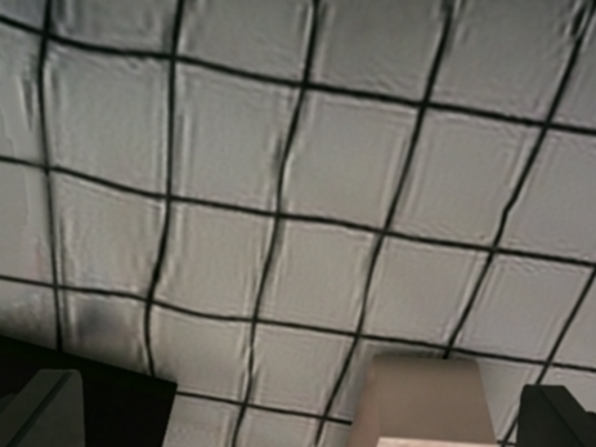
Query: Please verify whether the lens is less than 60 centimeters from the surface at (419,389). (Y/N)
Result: Y
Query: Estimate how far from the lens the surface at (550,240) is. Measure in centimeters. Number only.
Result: 25.3
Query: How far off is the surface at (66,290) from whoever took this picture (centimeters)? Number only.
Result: 27.2
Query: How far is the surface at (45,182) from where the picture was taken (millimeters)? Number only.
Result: 246
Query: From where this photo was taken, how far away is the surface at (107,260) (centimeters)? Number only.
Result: 26.3
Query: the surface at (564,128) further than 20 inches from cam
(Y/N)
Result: N
